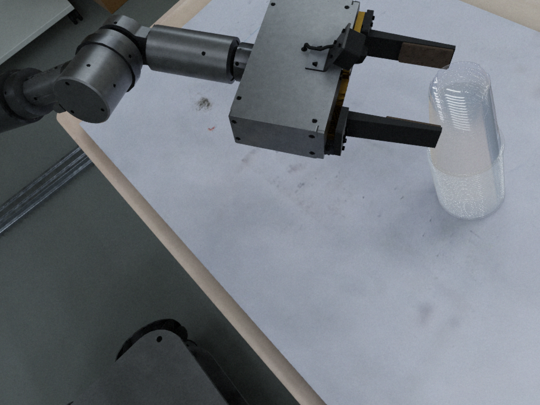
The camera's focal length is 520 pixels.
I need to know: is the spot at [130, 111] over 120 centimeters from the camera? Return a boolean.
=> False
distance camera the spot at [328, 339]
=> Roughly 55.3 centimeters
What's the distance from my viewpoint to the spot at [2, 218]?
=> Roughly 174.1 centimeters
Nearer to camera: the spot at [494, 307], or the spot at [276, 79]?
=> The spot at [276, 79]
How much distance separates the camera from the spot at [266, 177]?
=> Roughly 68.5 centimeters
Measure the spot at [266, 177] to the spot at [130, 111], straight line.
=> Roughly 29.6 centimeters
